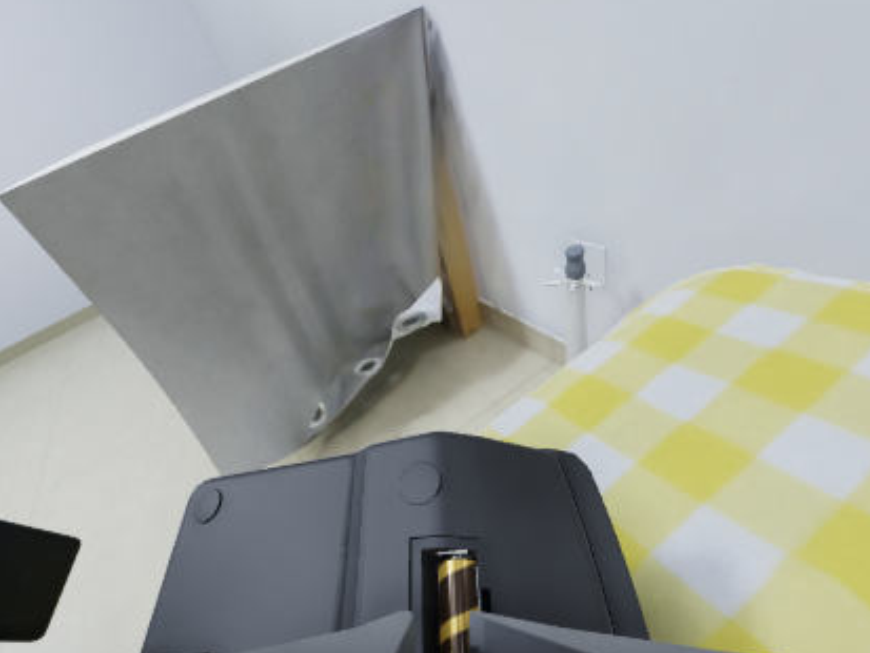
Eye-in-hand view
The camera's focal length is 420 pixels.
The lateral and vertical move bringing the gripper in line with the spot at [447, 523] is 0.004 meters to the right and 0.018 meters up.
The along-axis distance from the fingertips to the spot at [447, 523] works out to 0.021 meters.
